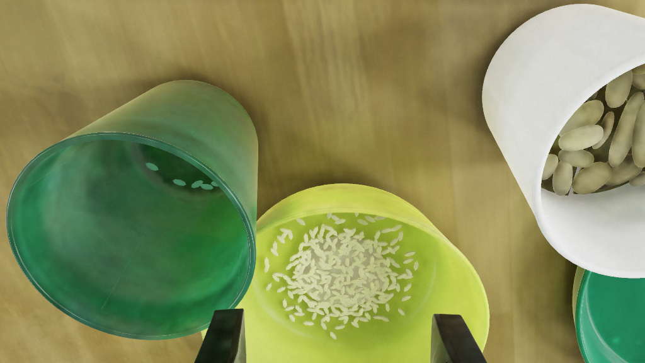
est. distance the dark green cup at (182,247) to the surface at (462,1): 15 centimetres
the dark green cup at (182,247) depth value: 22 centimetres
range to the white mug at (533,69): 17 centimetres
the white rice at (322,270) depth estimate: 26 centimetres
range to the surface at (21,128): 24 centimetres
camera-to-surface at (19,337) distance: 30 centimetres
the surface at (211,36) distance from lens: 22 centimetres
